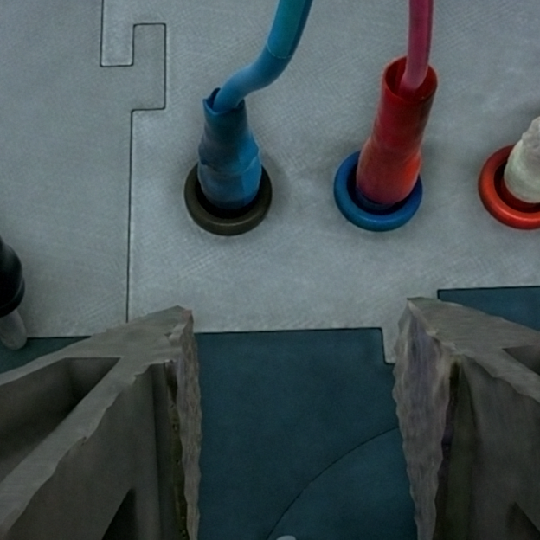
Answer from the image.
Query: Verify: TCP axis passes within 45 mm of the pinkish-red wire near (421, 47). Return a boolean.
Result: true
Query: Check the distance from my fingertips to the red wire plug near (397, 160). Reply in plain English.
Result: Distance from the fingertips to the red wire plug near (397, 160): 43 mm.
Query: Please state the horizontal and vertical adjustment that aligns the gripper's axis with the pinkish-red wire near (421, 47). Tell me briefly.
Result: The gripper should go 13 mm right and 29 mm up.
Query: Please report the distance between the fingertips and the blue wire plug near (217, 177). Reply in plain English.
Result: Distance from the fingertips to the blue wire plug near (217, 177): 43 mm.
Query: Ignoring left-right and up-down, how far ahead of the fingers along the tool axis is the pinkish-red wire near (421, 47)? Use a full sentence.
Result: Along the tool axis, the pinkish-red wire near (421, 47) sits beyond the tool tip by 14 mm.
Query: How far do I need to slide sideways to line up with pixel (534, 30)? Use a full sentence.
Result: I need to move sideways to line up with pixel (534, 30), and the move is 43 mm right.
